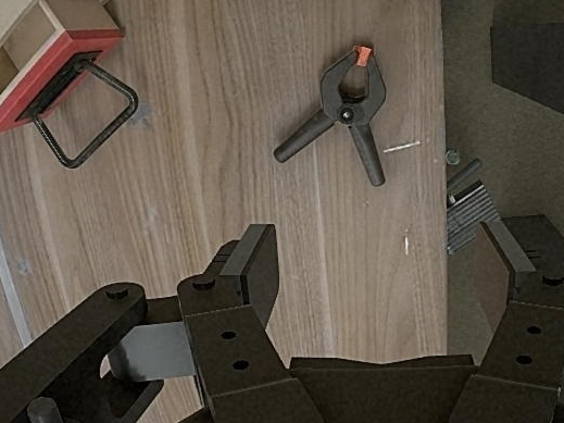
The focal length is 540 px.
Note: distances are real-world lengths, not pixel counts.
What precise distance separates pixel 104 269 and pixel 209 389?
484mm

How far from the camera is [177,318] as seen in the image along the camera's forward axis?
0.367 feet

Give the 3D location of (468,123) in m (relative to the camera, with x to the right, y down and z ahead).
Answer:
(0.465, -0.219, 1.266)

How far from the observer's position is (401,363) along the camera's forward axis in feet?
0.282

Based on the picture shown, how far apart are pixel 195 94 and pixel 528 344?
410mm

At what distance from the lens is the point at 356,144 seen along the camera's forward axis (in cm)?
41.8

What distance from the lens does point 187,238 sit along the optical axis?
0.495m

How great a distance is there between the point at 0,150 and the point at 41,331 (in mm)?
206

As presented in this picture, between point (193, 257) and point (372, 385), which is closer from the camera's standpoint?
point (372, 385)

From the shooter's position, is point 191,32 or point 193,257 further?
point 193,257

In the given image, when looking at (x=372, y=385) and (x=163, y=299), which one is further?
(x=163, y=299)

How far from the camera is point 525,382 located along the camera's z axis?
0.066 meters

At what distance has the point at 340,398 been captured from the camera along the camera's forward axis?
3.05 inches

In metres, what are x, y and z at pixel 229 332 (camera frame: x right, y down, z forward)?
(-0.009, 0.020, 0.087)

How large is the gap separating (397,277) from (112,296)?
389 millimetres

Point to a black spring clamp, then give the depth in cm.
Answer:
[358,115], 40.7 cm

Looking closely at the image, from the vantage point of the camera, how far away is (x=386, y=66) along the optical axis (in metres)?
0.414

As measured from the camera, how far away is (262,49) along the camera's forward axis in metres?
0.428
